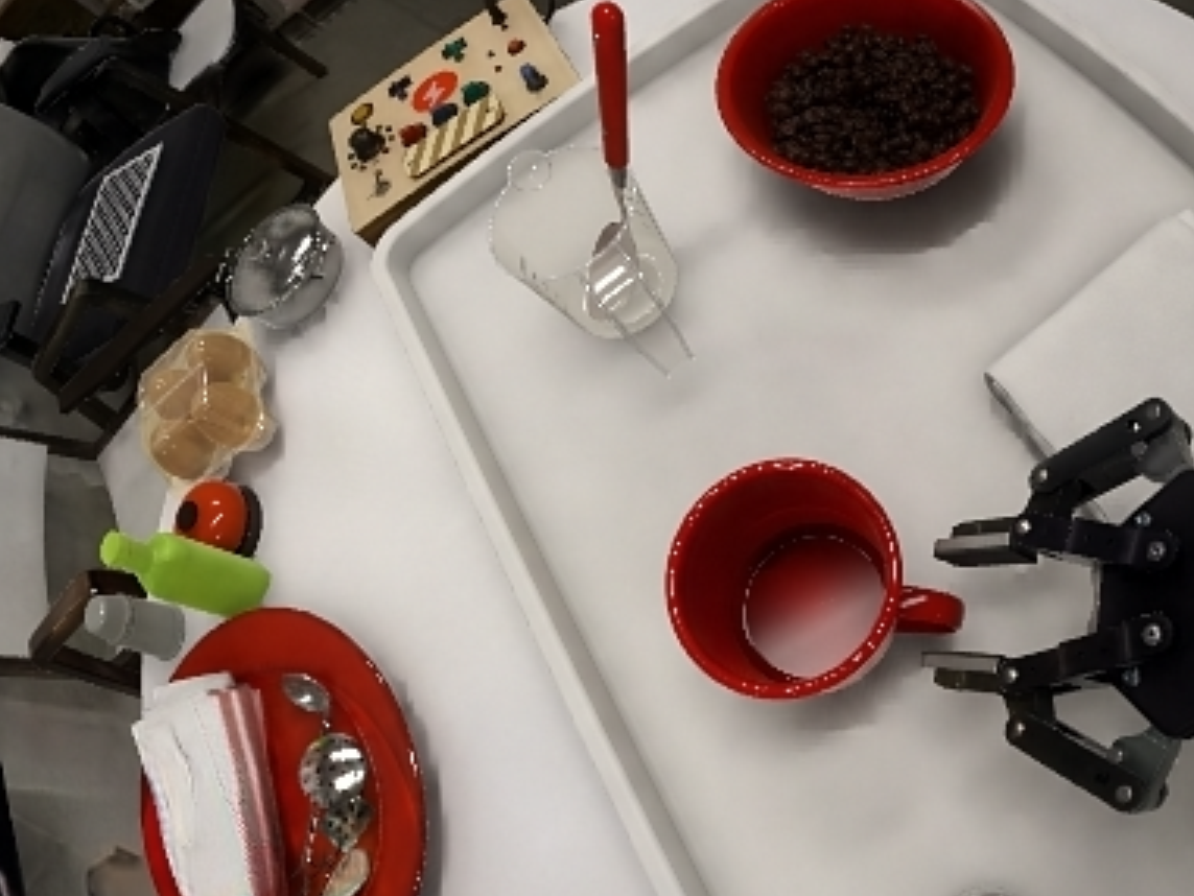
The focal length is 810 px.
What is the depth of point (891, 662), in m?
0.335
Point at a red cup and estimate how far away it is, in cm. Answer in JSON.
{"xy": [816, 618], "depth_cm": 35.6}
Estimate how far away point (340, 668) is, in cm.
45.9
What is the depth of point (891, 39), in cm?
39.4
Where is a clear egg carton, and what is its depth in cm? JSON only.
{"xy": [217, 405], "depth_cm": 51.6}
